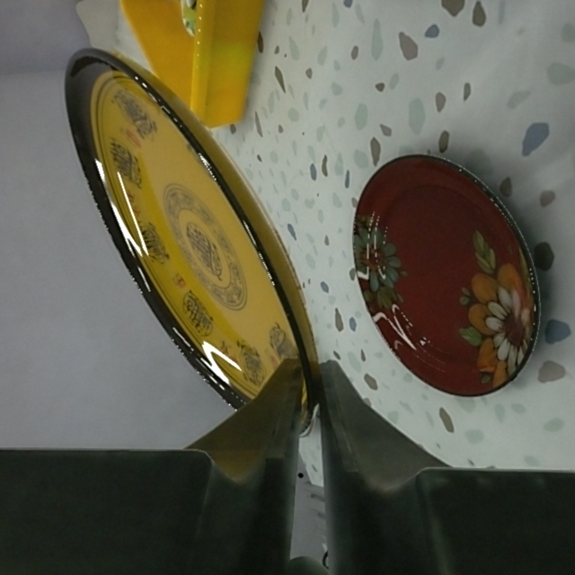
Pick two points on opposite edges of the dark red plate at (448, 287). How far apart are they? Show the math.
Physical size ≈ 15.5 cm
Edge pixels: (398, 157), (493, 392)
Size in the image = √((493 - 398)² + (392 - 157)²) = 253 px
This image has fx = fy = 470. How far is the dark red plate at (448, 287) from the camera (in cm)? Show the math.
Distance from the camera = focal length · physical size / size in the image = 470 · 15.5 / 253 = 28.8 cm
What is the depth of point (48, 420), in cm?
62.3
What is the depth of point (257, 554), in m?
0.07
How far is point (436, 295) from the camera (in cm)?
32.2
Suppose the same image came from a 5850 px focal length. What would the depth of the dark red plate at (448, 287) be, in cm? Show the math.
Distance from the camera = focal length · physical size / size in the image = 5850 · 15.5 / 253 = 358.4 cm
